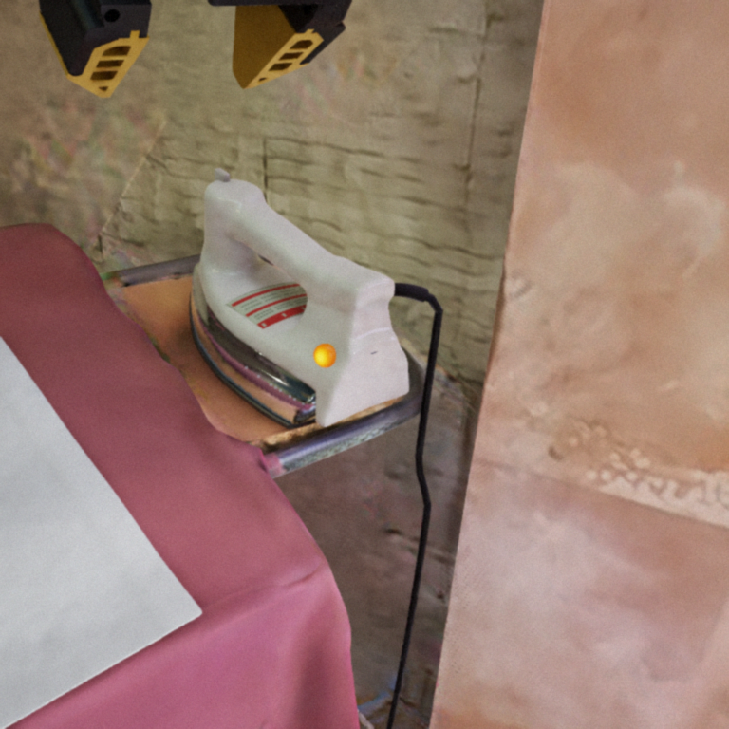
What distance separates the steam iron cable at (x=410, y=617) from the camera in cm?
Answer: Roughly 67.7 cm.
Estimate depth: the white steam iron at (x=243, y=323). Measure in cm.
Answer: Roughly 54.8 cm.
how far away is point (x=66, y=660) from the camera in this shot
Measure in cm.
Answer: Roughly 35.1 cm.
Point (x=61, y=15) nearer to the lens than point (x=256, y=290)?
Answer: Yes.
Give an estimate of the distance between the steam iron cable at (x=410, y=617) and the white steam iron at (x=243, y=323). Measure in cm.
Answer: Roughly 31.0 cm.
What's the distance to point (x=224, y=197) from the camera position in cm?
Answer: Roughly 56.7 cm.
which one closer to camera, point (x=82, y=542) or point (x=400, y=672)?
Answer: Point (x=82, y=542).
